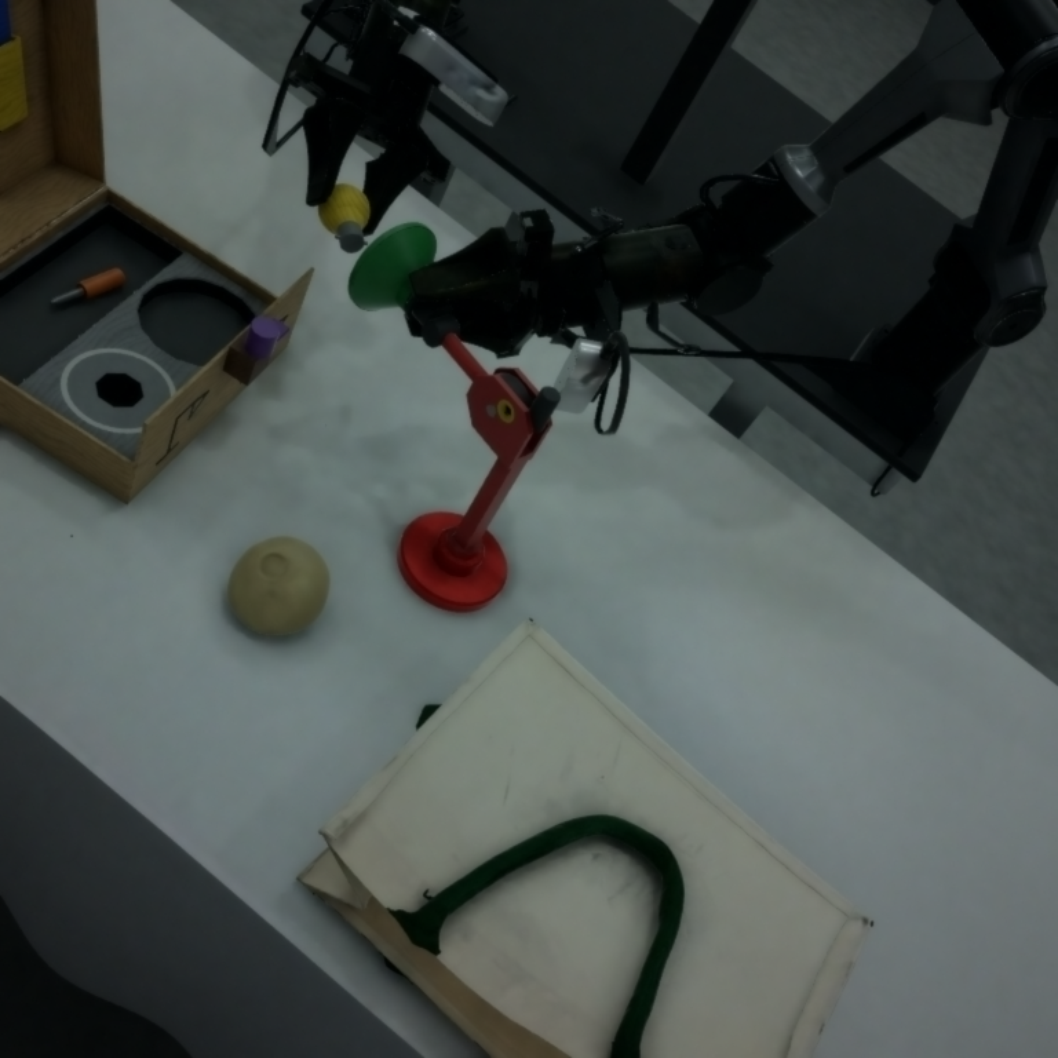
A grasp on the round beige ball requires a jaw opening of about 7.0 cm.
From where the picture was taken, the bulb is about 88.8 cm away.
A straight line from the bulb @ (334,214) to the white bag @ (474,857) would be 46.1 cm long.
